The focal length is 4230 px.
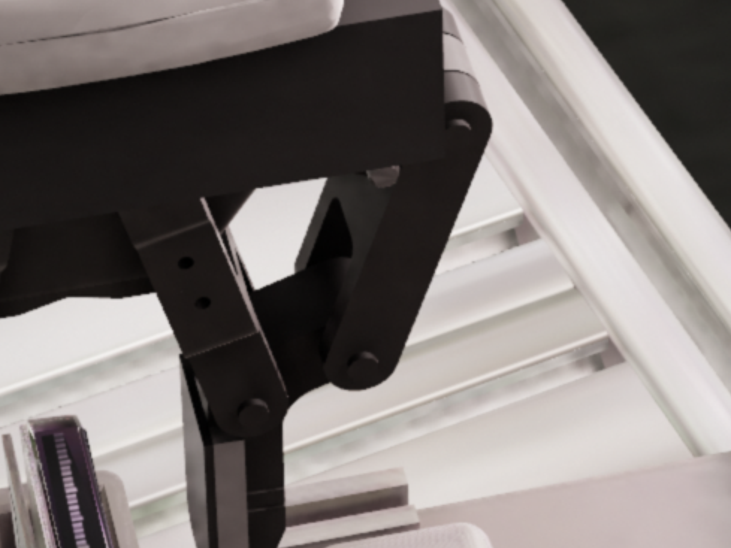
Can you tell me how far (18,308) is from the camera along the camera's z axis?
0.648 meters

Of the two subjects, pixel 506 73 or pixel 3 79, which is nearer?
pixel 3 79

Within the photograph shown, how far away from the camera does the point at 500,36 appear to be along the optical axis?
38.18 inches

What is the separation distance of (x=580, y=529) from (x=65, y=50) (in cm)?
34.5

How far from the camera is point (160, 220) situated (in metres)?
0.629

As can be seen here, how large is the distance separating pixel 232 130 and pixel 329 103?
1.3cm

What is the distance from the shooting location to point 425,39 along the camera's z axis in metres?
0.541

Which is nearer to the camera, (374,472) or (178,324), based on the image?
(178,324)

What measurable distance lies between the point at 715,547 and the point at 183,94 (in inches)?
12.74

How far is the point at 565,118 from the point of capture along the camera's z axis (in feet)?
3.115

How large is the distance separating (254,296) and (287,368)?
0.014 m

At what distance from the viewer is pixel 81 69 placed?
0.519 m

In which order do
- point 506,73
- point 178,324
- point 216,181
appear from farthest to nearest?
point 506,73 → point 178,324 → point 216,181

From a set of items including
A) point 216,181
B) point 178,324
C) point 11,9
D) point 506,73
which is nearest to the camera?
point 11,9

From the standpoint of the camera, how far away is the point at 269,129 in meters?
0.545

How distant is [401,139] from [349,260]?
128 mm

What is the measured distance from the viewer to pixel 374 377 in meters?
0.671

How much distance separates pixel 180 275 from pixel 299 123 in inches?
3.91

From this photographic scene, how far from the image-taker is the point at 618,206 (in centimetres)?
93.2

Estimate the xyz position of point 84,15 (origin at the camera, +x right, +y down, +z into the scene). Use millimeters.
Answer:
(-34, -31, 513)

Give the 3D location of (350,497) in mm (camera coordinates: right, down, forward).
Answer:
(-3, 43, 818)

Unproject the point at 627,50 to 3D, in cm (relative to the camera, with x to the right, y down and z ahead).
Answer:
(13.3, -11.4, 215.4)

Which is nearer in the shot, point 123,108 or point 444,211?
point 123,108
